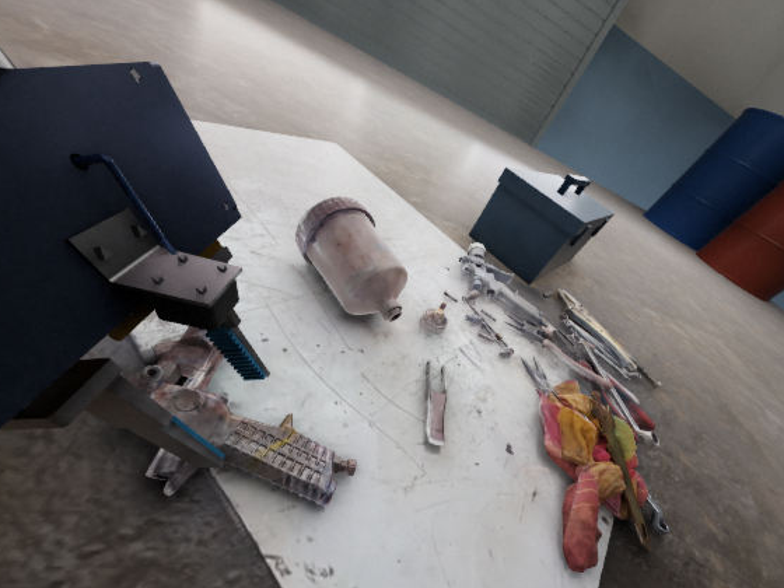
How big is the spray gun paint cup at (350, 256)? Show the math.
Actual size ≈ 13.3 cm
Endpoints: (323, 219), (397, 318)
Apparent size = √((397 - 323)² + (318 - 219)²) = 124 px
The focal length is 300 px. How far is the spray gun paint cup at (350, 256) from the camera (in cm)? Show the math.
Depth = focal length × actual size / apparent size = 300 × 13.3 / 124 = 32.2 cm
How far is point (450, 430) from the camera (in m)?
0.309
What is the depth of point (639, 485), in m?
0.340
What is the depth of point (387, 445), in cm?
27.0
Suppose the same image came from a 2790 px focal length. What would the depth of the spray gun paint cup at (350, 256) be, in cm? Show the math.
Depth = focal length × actual size / apparent size = 2790 × 13.3 / 124 = 299.2 cm
